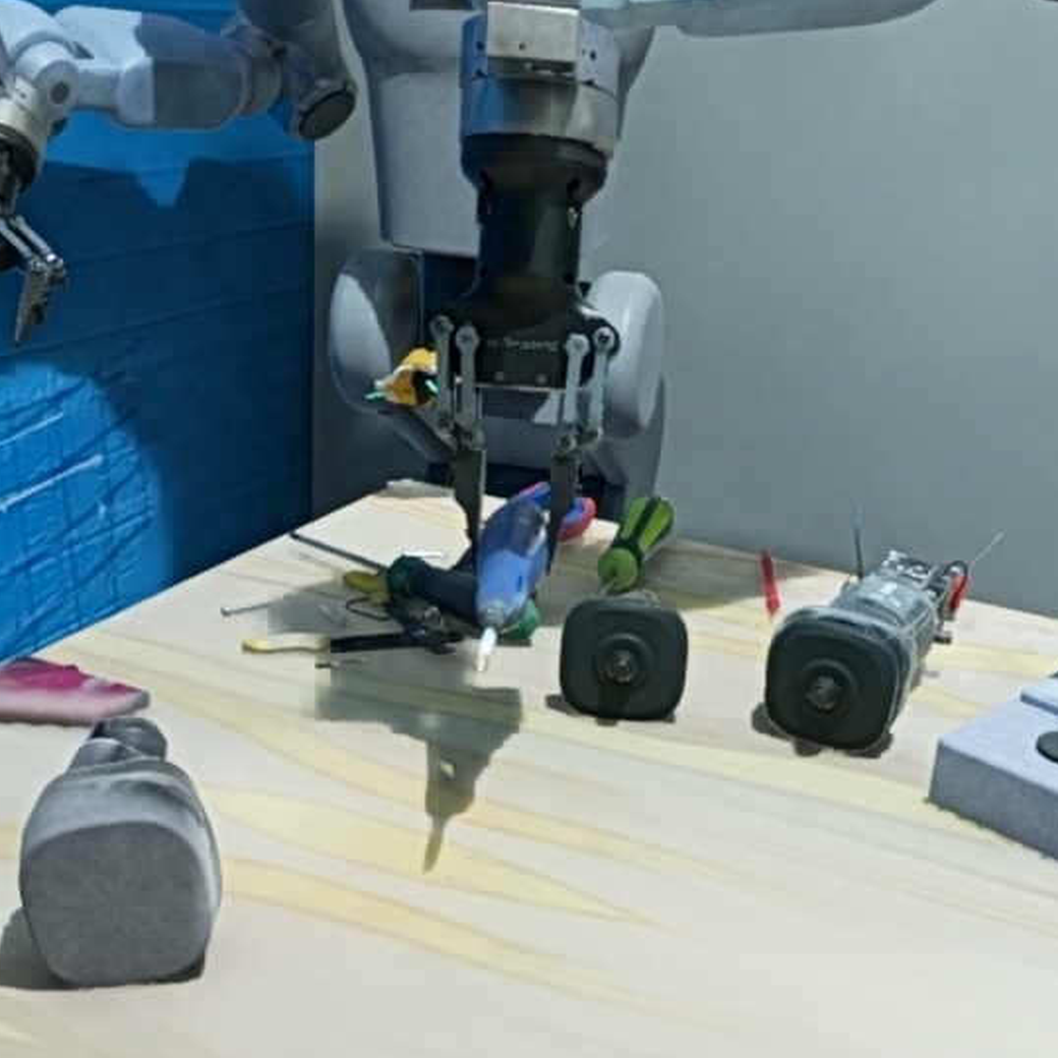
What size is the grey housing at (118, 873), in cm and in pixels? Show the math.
Real size ≈ 10.5 cm
Edge pixels: (85, 739), (145, 981)
Apparent size = √((145 - 85)² + (981 - 739)²) = 249 px
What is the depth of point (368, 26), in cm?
110.6
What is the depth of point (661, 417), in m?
1.584
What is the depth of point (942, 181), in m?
1.543
